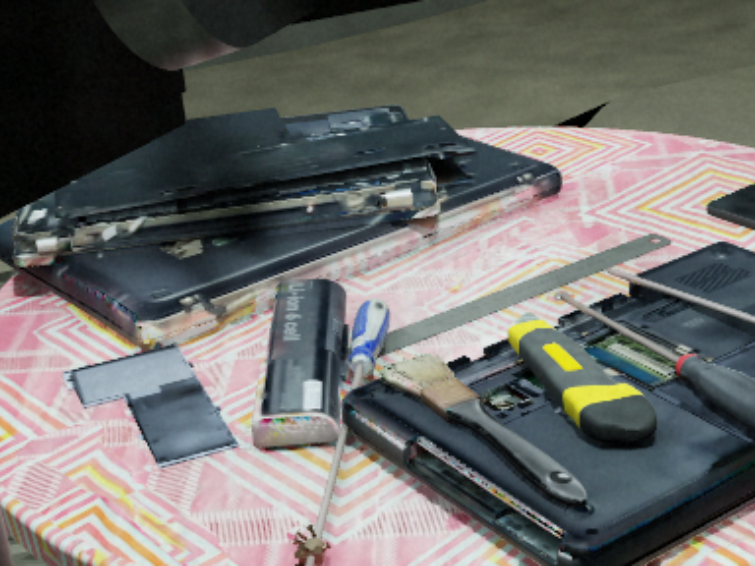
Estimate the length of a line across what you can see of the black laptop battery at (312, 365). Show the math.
Physical size: about 5.5 cm
Edge pixels: (263, 359), (347, 370)
Apparent size = sqrt((347 - 263)^2 + (370 - 359)^2) = 85 px
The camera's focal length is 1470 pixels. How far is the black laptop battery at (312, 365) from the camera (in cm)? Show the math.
Depth = focal length * physical size / apparent size = 1470 * 5.5 / 85 = 95.1 cm
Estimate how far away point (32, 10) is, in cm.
39.5
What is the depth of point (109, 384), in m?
0.988
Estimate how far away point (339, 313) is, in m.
1.033
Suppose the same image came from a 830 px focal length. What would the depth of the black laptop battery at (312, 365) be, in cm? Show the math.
Depth = focal length * physical size / apparent size = 830 * 5.5 / 85 = 53.7 cm
